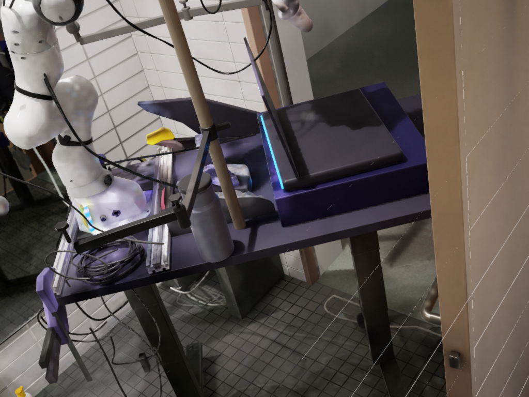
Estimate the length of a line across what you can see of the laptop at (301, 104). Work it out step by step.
Real size ≈ 29.9 cm
Edges: (260, 115), (360, 89)
Size in the image = √((360 − 260)² + (115 − 89)²) = 103 px
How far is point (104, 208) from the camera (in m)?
1.62
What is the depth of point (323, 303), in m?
2.56
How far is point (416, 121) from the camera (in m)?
1.80
